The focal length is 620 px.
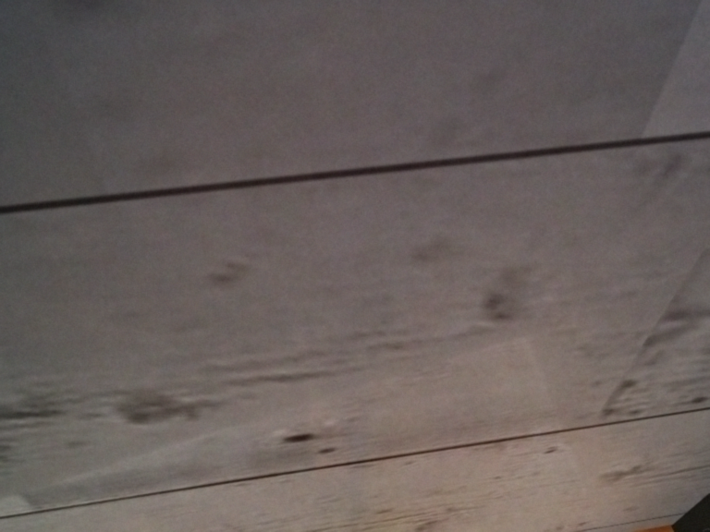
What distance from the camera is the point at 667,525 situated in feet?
0.924
